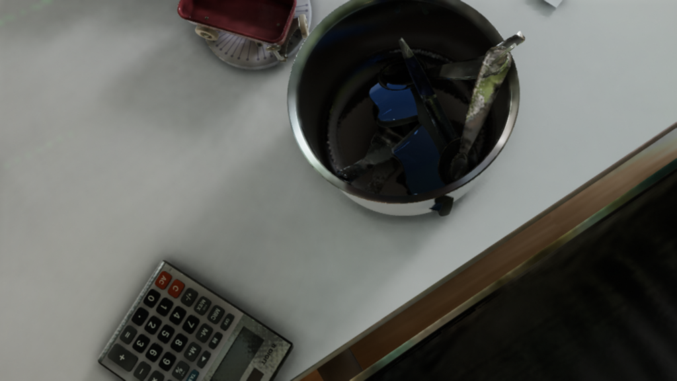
**Question:** Depth check: which is nearer the camera, the metal utensil near (455, 152) or the point at (578, 372)?
**Answer:** the metal utensil near (455, 152)

**Question:** Between the point at (578, 372) and the metal utensil near (455, 152), how far is it?
**Answer:** 0.339 m

**Question:** Please tell me the depth of the pen near (434, 104) as seen from the camera.
**Answer:** 0.642 m

**Question:** Which is farther out, the point at (600, 181) or the point at (43, 14)?
**Answer:** the point at (600, 181)

**Question:** What's the z-distance of the point at (395, 273) from the camera?
**Answer:** 0.670 m

